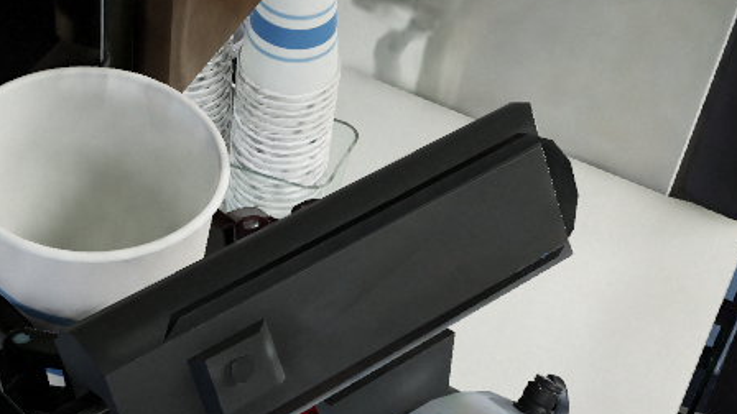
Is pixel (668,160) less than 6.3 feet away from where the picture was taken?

Yep.

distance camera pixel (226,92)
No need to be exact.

Approximately 5 feet.

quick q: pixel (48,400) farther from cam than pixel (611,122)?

Nope.

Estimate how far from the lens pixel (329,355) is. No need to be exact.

Approximately 1 foot.

